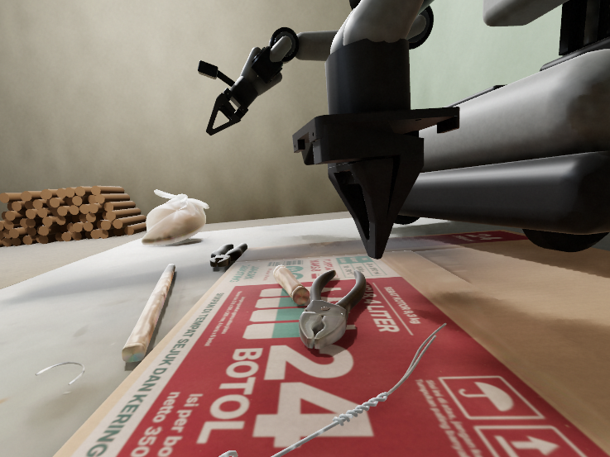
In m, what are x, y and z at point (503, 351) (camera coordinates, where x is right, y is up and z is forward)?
(0.104, -0.067, 0.174)

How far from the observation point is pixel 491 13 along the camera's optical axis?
1.863ft

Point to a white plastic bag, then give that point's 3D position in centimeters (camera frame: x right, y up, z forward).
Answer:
(187, 213), at (-28.3, 3.1, 71.6)

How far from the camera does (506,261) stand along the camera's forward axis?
0.358 metres

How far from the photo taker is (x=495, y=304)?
0.781 ft

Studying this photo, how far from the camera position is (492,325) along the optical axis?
0.673ft

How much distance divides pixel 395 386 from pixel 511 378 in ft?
0.180

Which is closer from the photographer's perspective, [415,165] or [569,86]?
[415,165]

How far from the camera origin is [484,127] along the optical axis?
0.374m

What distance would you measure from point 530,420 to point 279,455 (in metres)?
0.096

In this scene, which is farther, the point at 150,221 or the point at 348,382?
the point at 150,221

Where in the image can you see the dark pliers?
(331, 323)

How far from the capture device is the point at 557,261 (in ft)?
1.133

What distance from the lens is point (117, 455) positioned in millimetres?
106

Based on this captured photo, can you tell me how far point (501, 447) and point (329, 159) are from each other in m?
0.158

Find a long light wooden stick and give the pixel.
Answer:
[145,330]

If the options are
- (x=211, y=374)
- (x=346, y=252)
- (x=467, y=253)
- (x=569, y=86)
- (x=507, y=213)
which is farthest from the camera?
(x=346, y=252)

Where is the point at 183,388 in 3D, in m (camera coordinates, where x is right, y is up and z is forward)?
(-0.063, -0.082, 0.147)

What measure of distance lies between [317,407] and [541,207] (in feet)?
0.937

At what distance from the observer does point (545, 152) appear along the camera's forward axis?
0.327 m
